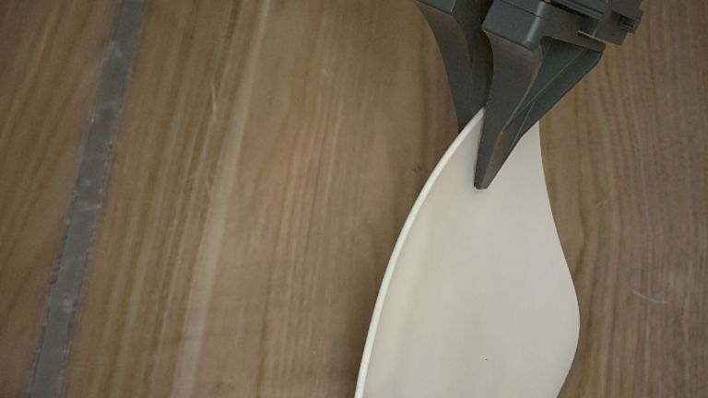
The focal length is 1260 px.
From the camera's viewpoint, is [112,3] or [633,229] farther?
[112,3]

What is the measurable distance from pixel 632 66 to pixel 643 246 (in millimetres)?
124

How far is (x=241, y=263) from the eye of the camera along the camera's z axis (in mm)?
727

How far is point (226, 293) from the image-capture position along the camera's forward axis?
71.9cm

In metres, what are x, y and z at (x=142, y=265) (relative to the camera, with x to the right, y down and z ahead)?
(-0.123, 0.039, 0.735)

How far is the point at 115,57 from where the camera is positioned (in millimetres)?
819

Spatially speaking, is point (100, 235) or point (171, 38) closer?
point (100, 235)

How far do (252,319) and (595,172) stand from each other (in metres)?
0.214

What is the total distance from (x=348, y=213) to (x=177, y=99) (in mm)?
142

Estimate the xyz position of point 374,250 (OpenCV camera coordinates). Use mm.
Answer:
(12, 29, 722)

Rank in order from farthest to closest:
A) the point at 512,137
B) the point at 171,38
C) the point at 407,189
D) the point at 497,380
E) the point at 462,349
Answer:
the point at 171,38, the point at 407,189, the point at 497,380, the point at 462,349, the point at 512,137

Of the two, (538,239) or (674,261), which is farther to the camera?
(674,261)

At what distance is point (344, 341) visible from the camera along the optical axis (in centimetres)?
69.4

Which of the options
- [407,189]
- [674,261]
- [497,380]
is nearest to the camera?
[497,380]

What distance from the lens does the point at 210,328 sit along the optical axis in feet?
2.323

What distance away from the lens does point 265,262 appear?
726 mm

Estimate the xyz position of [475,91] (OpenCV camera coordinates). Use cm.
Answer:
(4.9, -4.3, 50.8)

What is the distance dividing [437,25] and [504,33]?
0.138 feet

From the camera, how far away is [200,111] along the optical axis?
78.8 cm

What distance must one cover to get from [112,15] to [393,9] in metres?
0.188

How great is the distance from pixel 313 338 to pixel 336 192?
0.095 meters

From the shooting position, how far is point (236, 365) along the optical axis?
69.4 centimetres

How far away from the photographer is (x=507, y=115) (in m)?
0.503
